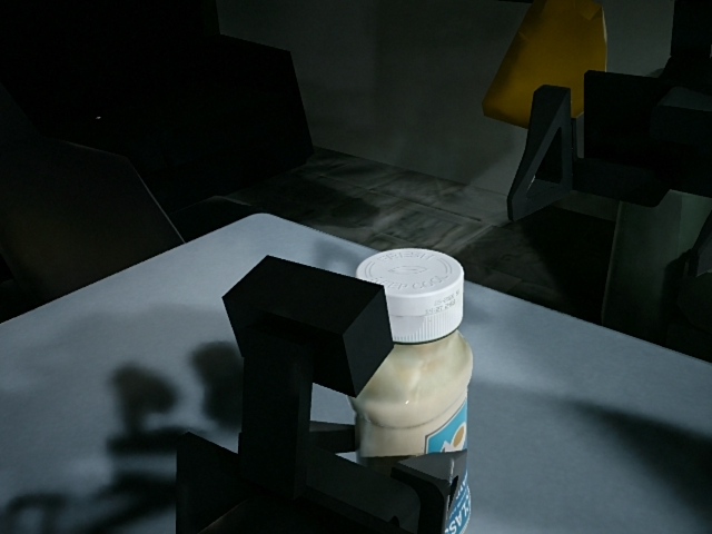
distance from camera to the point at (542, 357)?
Estimated at 59.1 centimetres.
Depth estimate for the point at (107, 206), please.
Around 159.2 centimetres.
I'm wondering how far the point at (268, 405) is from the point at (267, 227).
approx 69.0 centimetres
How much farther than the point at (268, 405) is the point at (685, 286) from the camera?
Around 136.0 centimetres deeper.
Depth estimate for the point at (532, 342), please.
61.2 centimetres from the camera.
